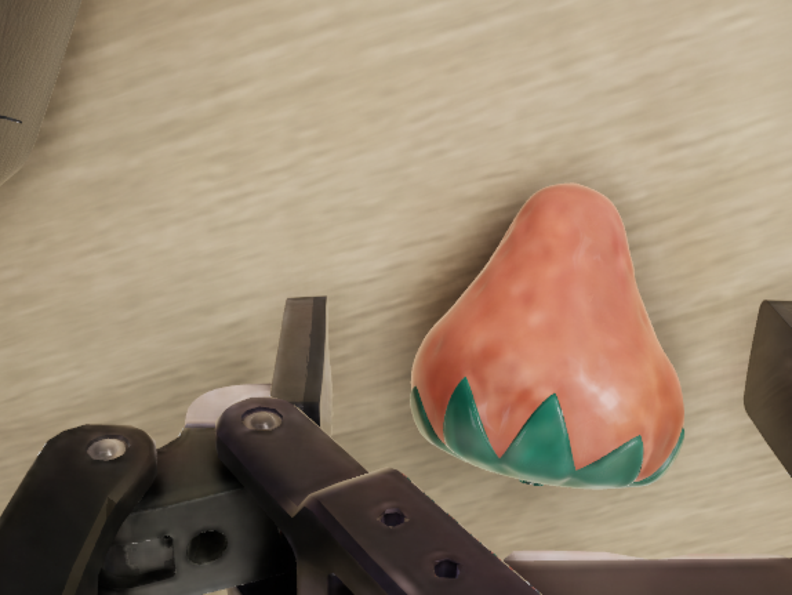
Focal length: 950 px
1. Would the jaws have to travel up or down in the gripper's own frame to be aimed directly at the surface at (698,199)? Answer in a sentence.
For pointing at the surface at (698,199), the required vertical shift in gripper coordinates is up.
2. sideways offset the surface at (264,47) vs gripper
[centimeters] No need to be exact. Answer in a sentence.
To be in line with the surface at (264,47), the fingertips should slide 5 cm left.
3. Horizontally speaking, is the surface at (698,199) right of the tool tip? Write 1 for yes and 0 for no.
1
